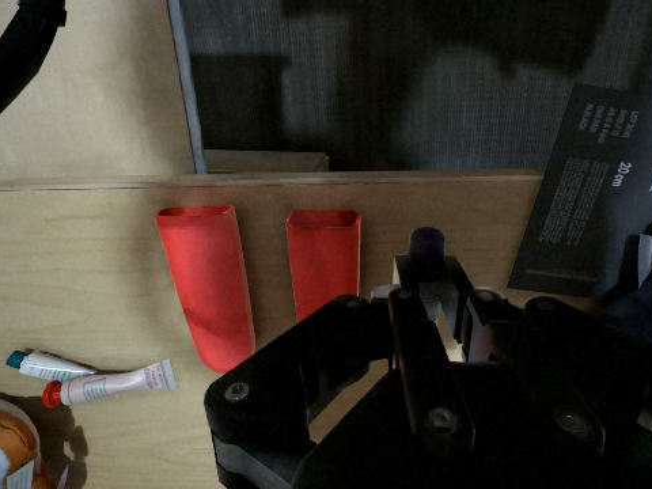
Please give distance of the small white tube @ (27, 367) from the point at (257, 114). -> 31.1 in
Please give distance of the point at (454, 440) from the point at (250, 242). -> 7.4 in
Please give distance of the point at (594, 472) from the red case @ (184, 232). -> 8.1 in
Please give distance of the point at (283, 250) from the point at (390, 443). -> 6.7 in
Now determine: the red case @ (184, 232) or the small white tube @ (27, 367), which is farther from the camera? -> the small white tube
